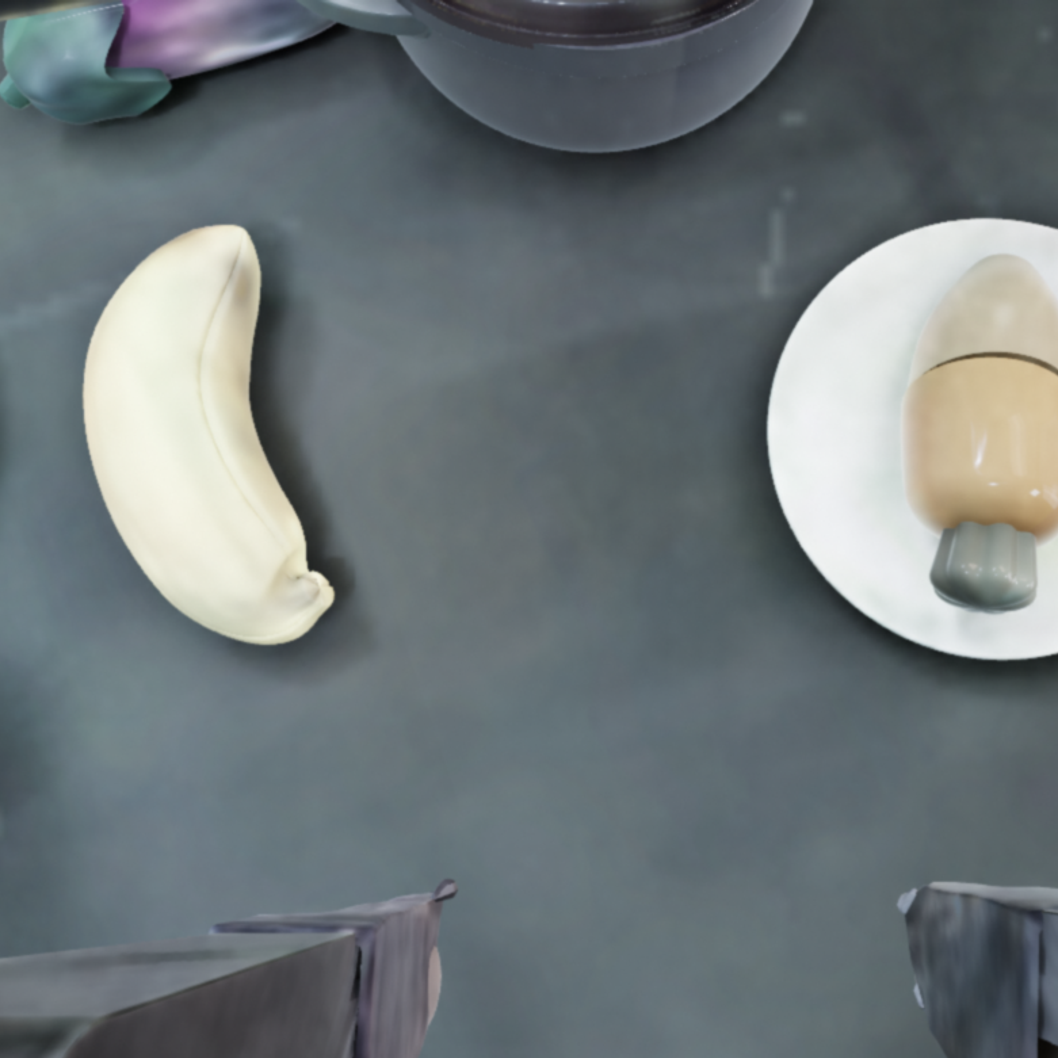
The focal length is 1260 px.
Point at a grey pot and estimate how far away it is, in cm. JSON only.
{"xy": [611, 110], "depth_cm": 27.0}
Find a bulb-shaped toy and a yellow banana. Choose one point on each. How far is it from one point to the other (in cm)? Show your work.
Bulb-shaped toy: pixel (958, 445), depth ≈ 24.7 cm
Yellow banana: pixel (191, 500), depth ≈ 25.4 cm
Gap across the image ≈ 15.3 cm
Depth gap = 25.4 - 24.7 = 0.7 cm
Distance = sqrt(gap across the image^2 + depth gap^2) = sqrt(15.3^2 + 0.7^2) = 15.3 cm
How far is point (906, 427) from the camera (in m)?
0.261
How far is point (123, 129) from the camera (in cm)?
30.4
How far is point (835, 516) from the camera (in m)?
0.275
